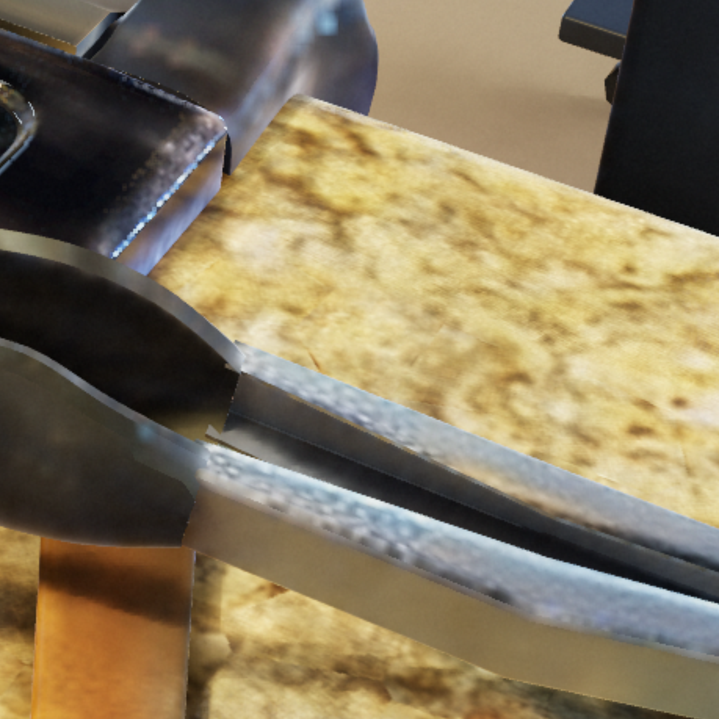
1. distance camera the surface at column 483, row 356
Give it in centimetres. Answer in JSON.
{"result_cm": 53.2}
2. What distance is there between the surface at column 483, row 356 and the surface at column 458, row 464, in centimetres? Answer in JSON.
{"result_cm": 7.4}
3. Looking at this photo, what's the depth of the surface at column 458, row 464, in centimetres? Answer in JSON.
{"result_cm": 46.0}
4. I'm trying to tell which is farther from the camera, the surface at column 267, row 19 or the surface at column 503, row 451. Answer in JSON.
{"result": "surface at column 267, row 19"}
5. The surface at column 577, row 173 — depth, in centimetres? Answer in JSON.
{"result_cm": 207.6}
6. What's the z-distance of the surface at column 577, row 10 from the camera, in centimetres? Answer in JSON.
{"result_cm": 207.4}
